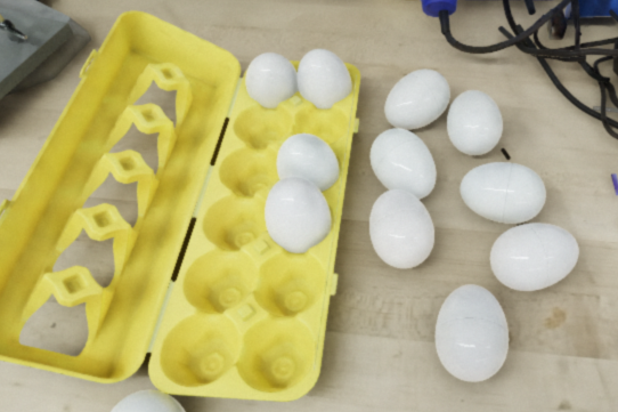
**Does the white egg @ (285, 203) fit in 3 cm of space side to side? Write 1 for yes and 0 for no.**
0

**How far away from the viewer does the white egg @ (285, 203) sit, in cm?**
I'd say 35.3 cm.

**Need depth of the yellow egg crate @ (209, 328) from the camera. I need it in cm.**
Roughly 35.1 cm from the viewpoint.

